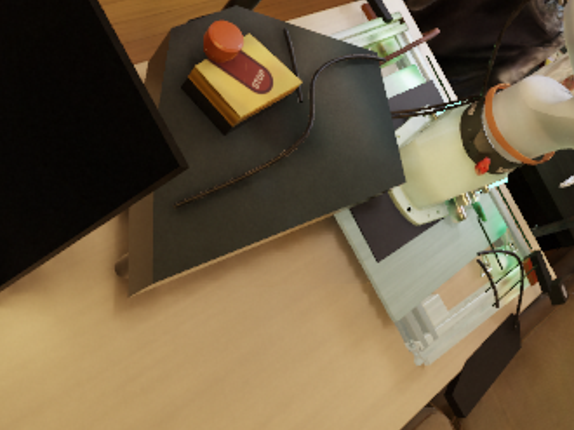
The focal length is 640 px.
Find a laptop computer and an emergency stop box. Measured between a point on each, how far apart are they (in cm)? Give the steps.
Laptop computer: at (4, 108), depth ≈ 54.1 cm
Emergency stop box: at (232, 56), depth ≈ 67.8 cm
Gap in the image plane ≈ 17.9 cm
Depth gap = 67.8 - 54.1 = 13.7 cm
Straight-line distance = √(gap in the image plane² + depth gap²) = √(17.9² + 13.7²) = 22.5 cm
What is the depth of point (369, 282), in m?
0.95
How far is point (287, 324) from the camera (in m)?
0.86
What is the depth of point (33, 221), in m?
0.56
